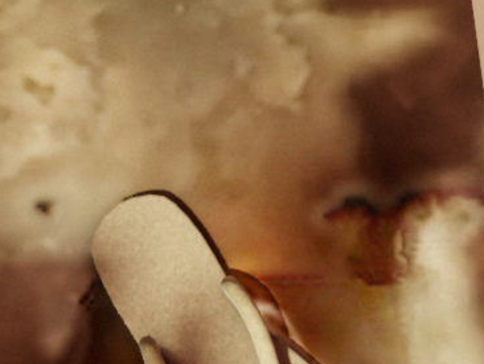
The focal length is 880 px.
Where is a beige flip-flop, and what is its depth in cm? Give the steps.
Location: (155, 242)
Opposite edges: (141, 350), (231, 275)
Size in the image = √((231 − 141)² + (350 − 275)²) = 117 px
Physical size ≈ 7.9 cm
Distance = focal length × physical size / size in the image = 880 × 7.9 / 117 = 59.4 cm
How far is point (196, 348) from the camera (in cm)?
60.2
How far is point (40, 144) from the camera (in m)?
0.678
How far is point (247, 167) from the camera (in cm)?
66.3
